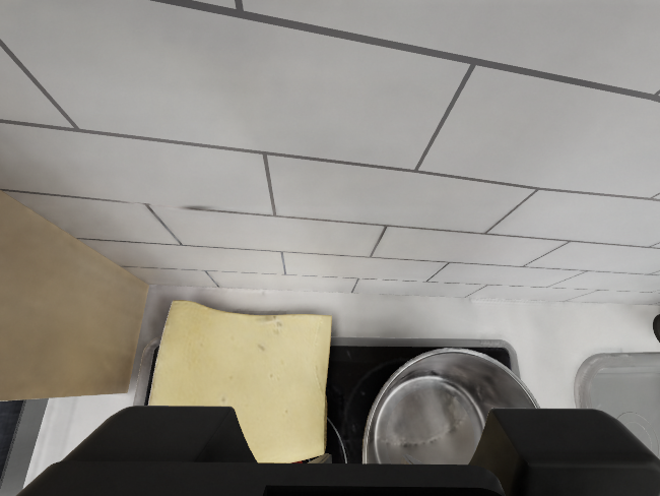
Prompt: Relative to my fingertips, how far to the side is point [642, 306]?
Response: 10.6 inches to the right.

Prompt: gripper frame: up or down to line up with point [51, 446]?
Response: Down.

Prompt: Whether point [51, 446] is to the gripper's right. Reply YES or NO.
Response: NO.

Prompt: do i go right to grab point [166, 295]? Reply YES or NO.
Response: NO.

